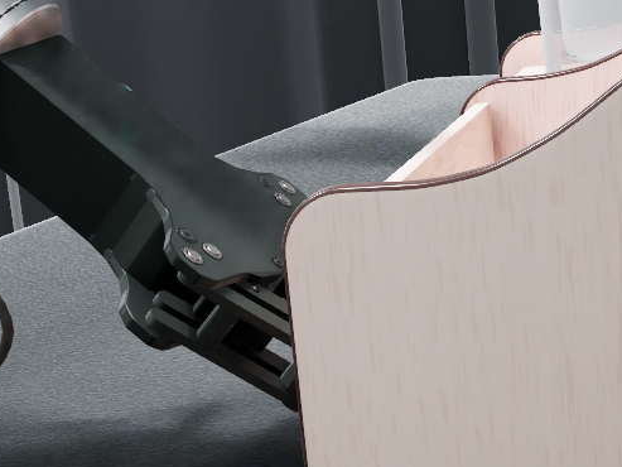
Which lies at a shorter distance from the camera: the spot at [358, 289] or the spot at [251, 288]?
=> the spot at [358, 289]
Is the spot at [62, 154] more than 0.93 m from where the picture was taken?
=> no
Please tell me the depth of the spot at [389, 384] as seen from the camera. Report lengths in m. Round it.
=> approx. 0.38 m
